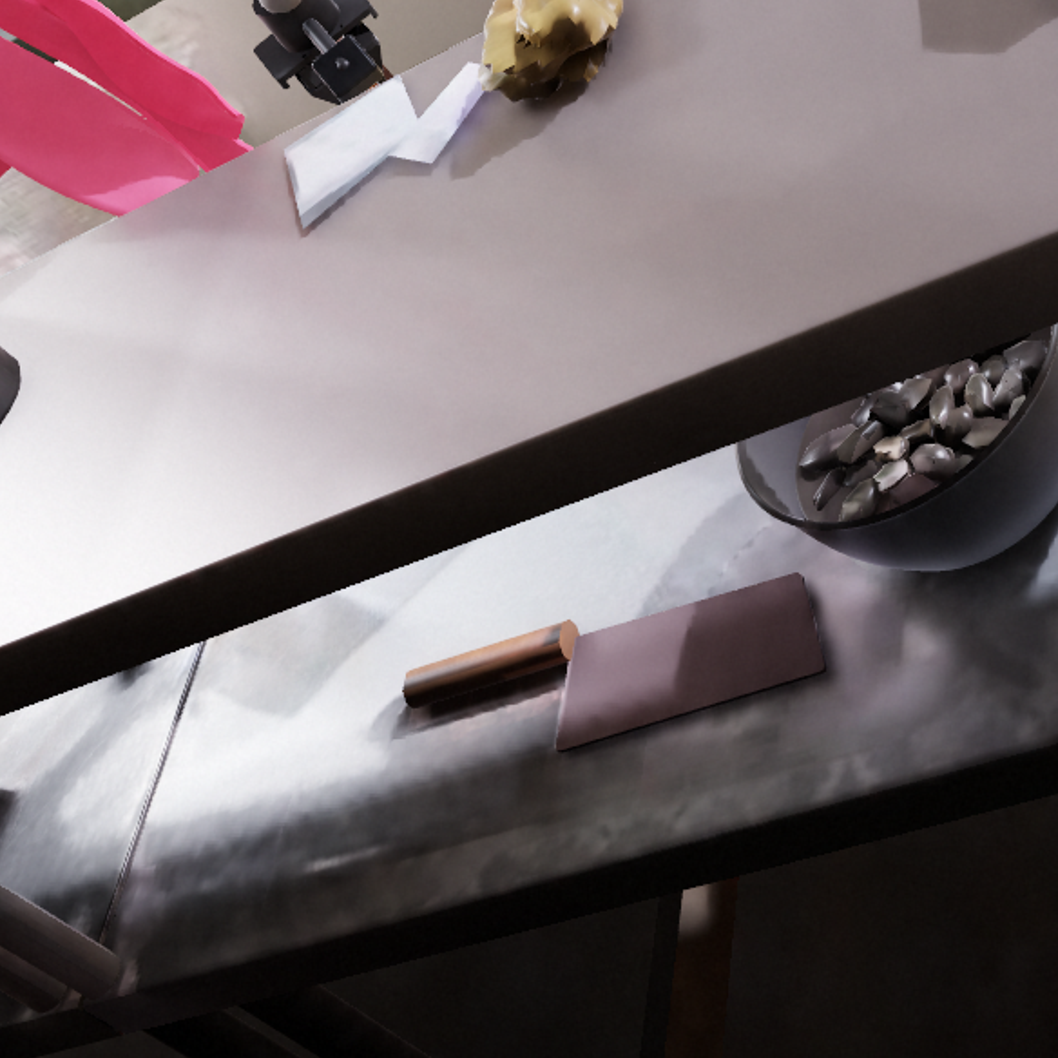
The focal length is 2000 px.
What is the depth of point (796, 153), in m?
0.857
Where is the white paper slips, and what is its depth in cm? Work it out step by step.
Position in the image: (317, 162)
Endpoints: (293, 189), (407, 92)
Span in pixels = √((407 - 293)² + (189 - 92)²) = 150 px
Actual span ≈ 8.4 cm
Distance = focal length · actual span / span in pixels = 2000 · 8.4 / 150 = 112.0 cm
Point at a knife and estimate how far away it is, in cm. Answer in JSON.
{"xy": [709, 654], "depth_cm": 112.7}
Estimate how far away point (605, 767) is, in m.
1.122
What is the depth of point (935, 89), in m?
0.828
